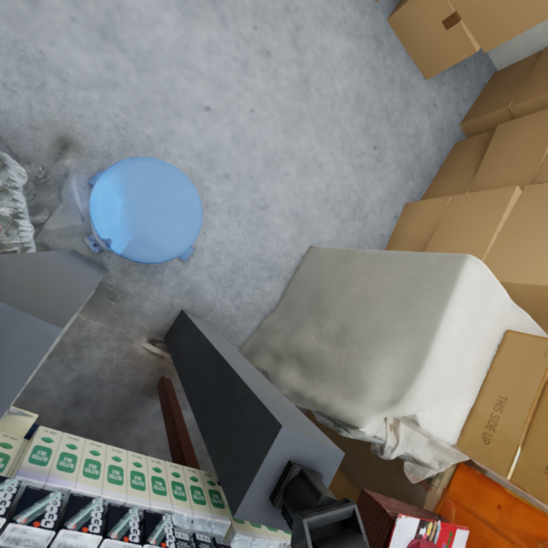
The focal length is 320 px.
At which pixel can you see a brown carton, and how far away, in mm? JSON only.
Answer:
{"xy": [527, 367], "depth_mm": 870}

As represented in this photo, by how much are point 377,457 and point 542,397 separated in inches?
25.50

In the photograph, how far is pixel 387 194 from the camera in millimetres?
1799

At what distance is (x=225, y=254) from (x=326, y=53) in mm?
1098

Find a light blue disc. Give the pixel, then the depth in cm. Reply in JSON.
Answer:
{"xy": [125, 200], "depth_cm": 93.5}

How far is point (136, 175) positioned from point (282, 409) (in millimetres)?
778

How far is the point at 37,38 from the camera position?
104.2cm

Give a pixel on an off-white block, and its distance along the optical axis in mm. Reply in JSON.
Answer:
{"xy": [391, 367], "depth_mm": 879}

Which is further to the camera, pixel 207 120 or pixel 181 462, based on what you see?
pixel 207 120

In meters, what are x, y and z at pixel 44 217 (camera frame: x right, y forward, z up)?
(-0.798, 1.098, 0.197)

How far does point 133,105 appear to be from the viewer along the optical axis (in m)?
1.186

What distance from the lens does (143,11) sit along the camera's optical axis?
3.839 feet

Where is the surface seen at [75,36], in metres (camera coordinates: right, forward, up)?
(-0.682, 1.087, 0.817)

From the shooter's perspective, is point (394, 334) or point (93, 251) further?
point (93, 251)

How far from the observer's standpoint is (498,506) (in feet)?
3.156

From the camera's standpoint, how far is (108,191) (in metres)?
0.914

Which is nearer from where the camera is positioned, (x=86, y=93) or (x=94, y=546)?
(x=94, y=546)

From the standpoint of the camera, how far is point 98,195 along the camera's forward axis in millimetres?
903

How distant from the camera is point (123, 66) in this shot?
3.799 feet

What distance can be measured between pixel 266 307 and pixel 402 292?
70.3cm
